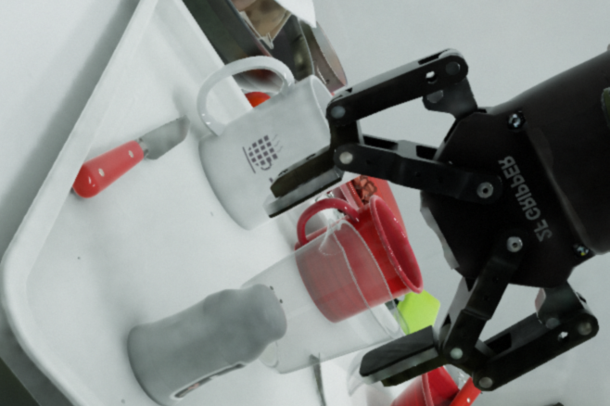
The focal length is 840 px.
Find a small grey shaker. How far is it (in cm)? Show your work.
Position in the image: (194, 344)
Opposite edges: (134, 375), (280, 302)
Span in pixels = sqrt((280 - 134)**2 + (375 - 302)**2) = 163 px
Real span ~ 7.7 cm
Distance from the camera = focal length * real span / span in pixels = 840 * 7.7 / 163 = 39.7 cm
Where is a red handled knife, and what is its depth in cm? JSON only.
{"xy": [87, 179], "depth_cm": 41.8}
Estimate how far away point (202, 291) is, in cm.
50.9
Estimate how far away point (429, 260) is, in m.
1.59
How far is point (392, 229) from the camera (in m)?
0.75
